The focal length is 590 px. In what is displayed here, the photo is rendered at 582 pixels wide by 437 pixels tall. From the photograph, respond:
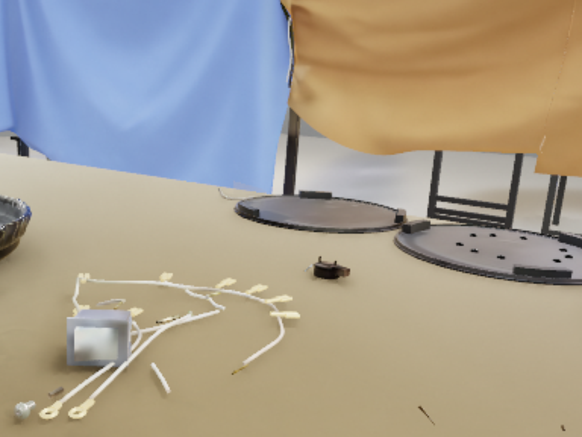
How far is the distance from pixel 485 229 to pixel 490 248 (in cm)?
9.0

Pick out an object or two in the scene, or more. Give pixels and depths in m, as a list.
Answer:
- grey connector block [100, 331]: 0.285 m
- dark grey disc [303, 217]: 0.678 m
- white wires [202, 289]: 0.401 m

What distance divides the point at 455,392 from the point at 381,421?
52mm

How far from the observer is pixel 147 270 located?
45.1 cm

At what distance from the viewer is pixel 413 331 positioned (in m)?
0.37

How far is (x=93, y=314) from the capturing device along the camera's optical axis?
29.7 cm

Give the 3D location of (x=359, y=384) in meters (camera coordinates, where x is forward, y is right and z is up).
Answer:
(0.294, 0.034, -0.082)

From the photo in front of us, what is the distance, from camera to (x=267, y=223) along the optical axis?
2.087ft

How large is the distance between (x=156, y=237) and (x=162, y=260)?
7.7cm

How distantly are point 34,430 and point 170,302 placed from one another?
160mm

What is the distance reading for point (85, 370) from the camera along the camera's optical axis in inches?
11.21

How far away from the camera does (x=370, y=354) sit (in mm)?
331

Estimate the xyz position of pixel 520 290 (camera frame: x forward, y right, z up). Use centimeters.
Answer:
(46.9, 17.6, -5.6)

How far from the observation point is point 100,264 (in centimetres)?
45.8

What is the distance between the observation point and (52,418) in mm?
240
